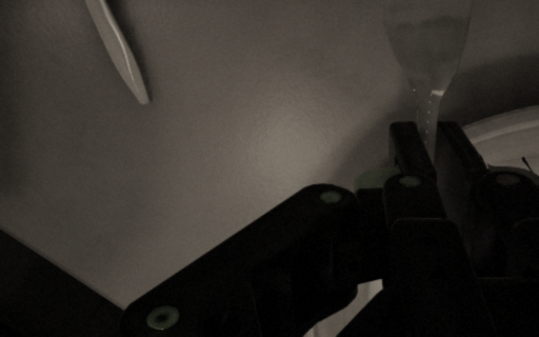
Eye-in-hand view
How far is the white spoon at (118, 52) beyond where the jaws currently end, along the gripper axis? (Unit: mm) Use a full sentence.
Measured along the approach axis, the fingertips are short of the white spoon at (118, 52) by 72 mm.
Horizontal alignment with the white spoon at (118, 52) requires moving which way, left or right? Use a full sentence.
Relative to the end effector, the white spoon at (118, 52) falls on the left.
